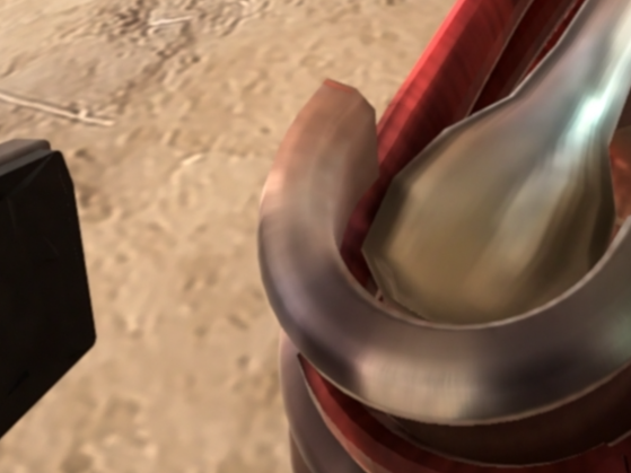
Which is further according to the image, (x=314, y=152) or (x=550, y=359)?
(x=314, y=152)

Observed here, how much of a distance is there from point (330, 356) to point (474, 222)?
0.091 ft

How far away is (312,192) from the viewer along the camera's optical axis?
76 millimetres

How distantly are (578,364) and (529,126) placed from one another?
0.04 m

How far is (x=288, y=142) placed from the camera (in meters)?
0.08

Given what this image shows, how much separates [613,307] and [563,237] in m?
0.02

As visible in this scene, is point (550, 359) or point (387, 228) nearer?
point (550, 359)

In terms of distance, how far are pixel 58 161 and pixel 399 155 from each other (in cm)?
4.4

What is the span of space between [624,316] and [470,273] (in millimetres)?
24

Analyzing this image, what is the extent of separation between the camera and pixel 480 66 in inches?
4.34

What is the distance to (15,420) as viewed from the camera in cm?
7.3

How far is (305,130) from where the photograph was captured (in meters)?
0.08

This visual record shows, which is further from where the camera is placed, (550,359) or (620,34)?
(620,34)

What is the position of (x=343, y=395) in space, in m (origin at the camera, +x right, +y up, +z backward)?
(0.003, -0.018, -0.079)

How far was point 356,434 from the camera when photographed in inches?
2.98

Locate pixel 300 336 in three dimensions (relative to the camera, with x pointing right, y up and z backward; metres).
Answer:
(-0.001, -0.010, -0.068)

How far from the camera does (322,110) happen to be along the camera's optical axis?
8.1cm

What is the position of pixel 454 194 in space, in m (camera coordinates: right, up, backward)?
(0.017, 0.005, -0.085)

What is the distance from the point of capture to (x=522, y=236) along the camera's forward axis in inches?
3.13

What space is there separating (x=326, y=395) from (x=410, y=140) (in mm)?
40

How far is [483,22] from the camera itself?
0.11m
